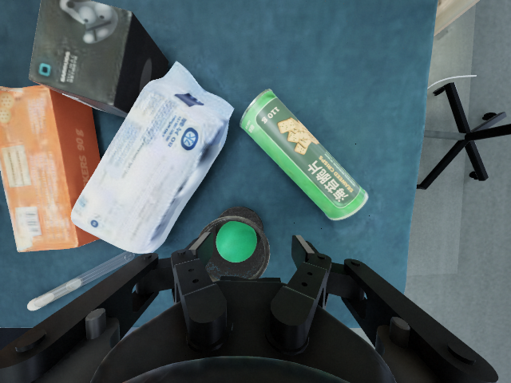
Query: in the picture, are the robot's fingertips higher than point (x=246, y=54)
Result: No.
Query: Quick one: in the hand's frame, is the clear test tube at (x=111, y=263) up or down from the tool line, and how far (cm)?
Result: 8.2 cm down.
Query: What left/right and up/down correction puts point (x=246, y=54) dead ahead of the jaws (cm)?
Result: 1.2 cm to the left, 25.9 cm up.
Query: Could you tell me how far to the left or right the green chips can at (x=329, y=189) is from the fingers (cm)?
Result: 10.1 cm to the right.
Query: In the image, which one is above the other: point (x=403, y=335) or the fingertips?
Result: The fingertips.
